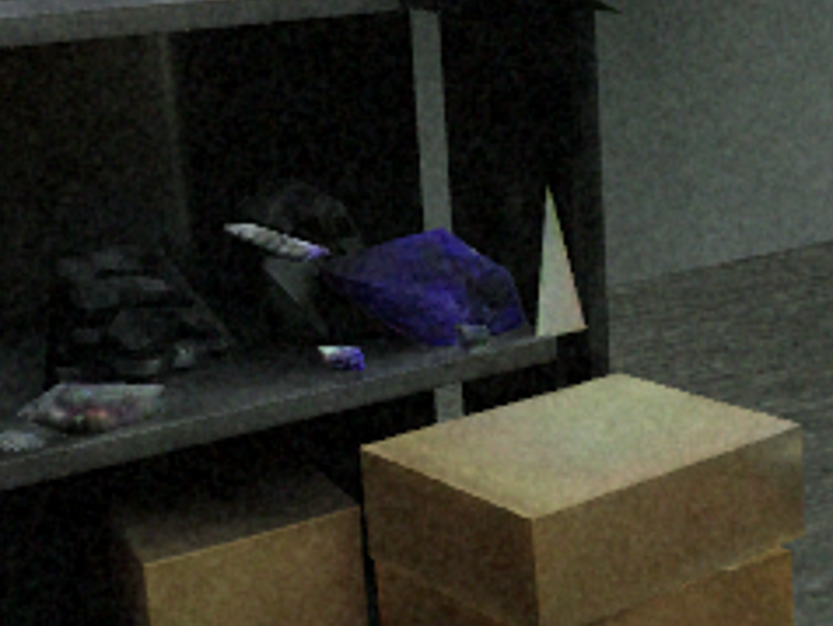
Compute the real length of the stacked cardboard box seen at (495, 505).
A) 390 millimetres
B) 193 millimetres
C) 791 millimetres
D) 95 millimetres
A
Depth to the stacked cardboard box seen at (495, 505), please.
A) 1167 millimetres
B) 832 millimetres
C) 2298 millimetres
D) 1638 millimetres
A
